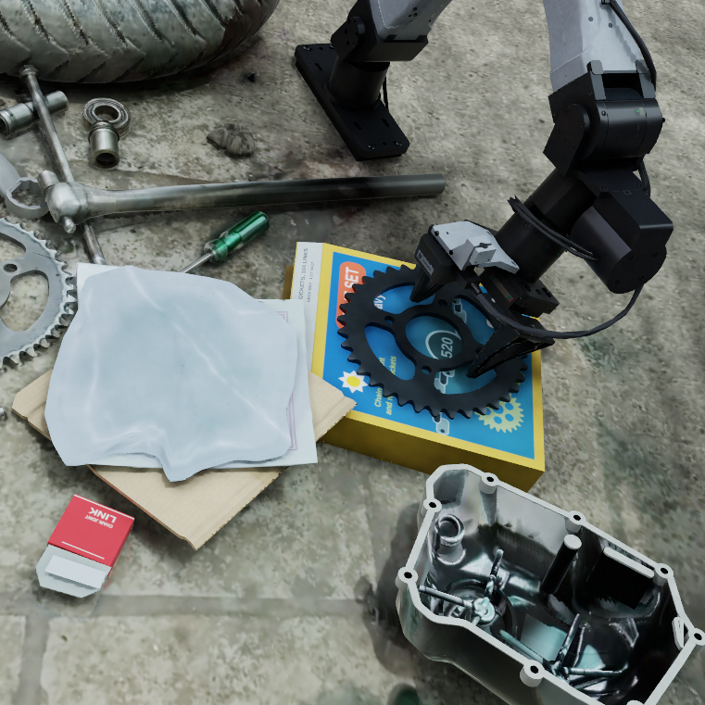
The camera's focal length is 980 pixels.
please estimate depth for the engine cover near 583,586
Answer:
The distance between the lens and the engine cover near 583,586 is 84 cm.
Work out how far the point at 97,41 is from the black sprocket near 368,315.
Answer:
The direct distance between the point at 97,41 and the black sprocket near 368,315 works out to 42 cm.
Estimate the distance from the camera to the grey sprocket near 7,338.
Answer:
In this image, the depth of the grey sprocket near 7,338 is roughly 86 cm.
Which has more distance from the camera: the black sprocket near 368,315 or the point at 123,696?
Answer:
Ranking the point at 123,696 and the black sprocket near 368,315 by depth, the farther comes out as the black sprocket near 368,315.
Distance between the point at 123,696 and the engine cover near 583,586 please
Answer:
In the real scene, the point at 123,696 and the engine cover near 583,586 are separated by 39 cm, point to point.
